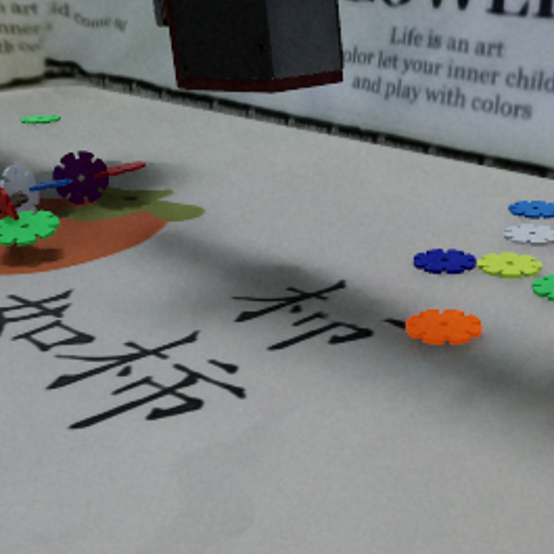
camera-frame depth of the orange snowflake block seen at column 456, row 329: 37 centimeters
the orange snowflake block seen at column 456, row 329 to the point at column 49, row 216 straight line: 24 centimeters
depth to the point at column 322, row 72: 40 centimeters
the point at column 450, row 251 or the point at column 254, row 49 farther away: the point at column 450, row 251
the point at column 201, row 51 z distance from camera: 41 centimeters
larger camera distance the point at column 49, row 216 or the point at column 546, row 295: the point at column 49, row 216
